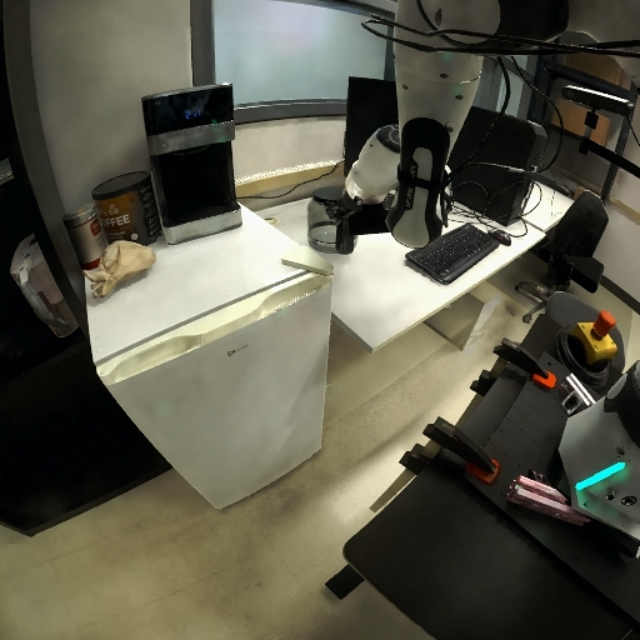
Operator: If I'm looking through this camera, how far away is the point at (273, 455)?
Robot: 916 mm
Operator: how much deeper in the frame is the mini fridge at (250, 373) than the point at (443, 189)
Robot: 222 mm
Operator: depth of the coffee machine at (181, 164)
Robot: 708 mm
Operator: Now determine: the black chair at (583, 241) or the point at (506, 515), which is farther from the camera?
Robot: the black chair at (583, 241)
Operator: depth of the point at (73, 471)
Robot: 923 mm
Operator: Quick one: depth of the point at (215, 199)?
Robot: 791 mm
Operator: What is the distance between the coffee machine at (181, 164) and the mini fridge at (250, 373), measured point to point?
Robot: 574 mm
